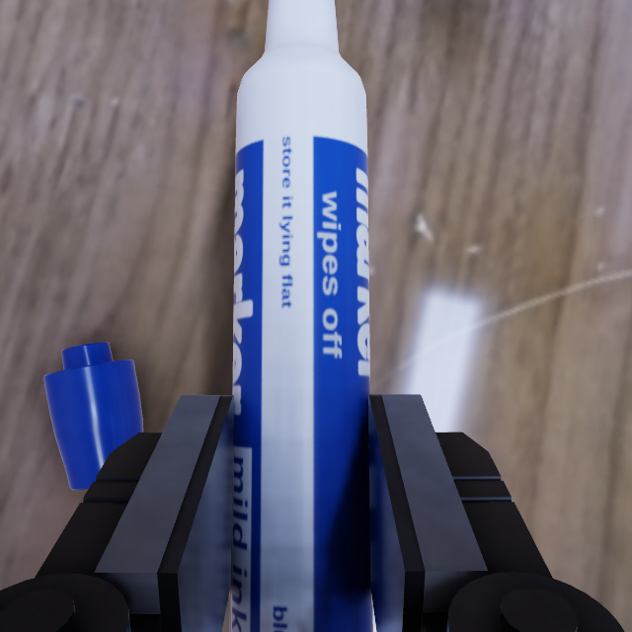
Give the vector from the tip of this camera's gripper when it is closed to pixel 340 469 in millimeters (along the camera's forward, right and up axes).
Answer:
(-5, 5, 3)

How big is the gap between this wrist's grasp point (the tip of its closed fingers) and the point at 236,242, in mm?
33

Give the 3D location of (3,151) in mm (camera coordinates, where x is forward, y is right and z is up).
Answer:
(156, -72, 38)

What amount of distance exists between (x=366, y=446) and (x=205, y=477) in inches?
0.98

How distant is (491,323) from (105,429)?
8.6 centimetres

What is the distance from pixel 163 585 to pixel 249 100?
60mm

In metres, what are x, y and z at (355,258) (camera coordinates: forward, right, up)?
(0.086, 0.005, 0.007)

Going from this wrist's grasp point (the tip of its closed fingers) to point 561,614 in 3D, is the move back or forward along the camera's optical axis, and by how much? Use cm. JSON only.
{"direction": "back", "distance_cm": 4.0}

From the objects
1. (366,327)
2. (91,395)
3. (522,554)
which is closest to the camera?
(522,554)

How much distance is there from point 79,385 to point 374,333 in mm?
63

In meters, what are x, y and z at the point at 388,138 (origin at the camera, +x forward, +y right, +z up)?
(0.157, 0.017, 0.041)

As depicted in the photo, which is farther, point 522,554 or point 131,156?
point 131,156

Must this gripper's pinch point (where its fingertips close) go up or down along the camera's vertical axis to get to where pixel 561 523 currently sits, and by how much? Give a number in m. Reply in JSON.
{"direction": "down", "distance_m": 0.024}

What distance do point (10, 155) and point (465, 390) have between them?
11.7 cm

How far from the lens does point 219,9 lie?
16.1 cm

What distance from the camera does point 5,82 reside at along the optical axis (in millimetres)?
158

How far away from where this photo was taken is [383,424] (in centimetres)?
7.8

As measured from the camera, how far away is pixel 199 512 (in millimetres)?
63

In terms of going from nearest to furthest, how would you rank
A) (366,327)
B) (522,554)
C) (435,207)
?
(522,554), (366,327), (435,207)

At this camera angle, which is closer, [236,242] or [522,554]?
[522,554]

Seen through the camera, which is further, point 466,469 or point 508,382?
point 508,382

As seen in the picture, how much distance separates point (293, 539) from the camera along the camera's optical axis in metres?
0.078

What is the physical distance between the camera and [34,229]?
15.4 cm

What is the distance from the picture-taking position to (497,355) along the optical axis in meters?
0.151

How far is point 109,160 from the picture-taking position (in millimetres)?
156

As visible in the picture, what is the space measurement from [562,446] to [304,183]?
0.097m

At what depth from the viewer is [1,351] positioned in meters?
0.150
